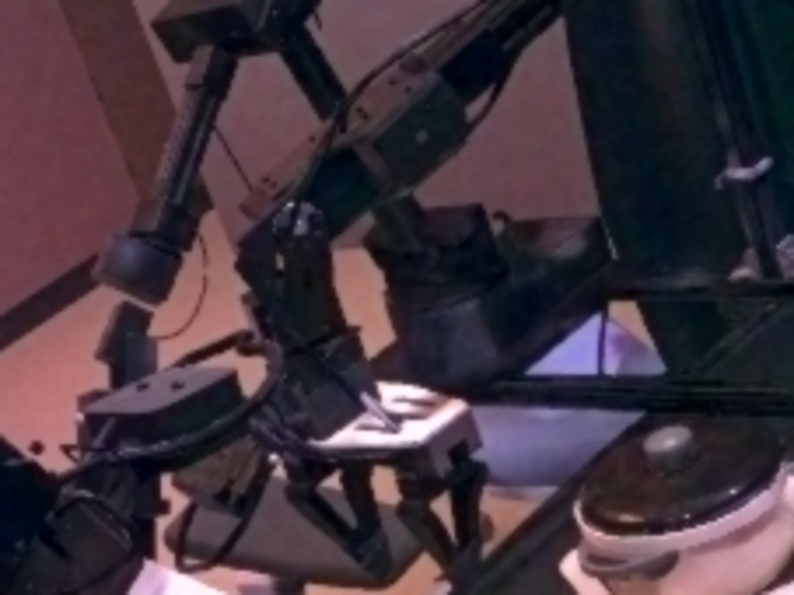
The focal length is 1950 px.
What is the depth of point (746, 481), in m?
1.045
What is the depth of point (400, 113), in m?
0.978
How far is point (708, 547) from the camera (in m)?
1.050
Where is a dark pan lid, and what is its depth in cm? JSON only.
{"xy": [669, 484], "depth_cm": 106.8}
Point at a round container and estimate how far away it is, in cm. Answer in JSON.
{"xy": [743, 561], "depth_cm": 105.5}
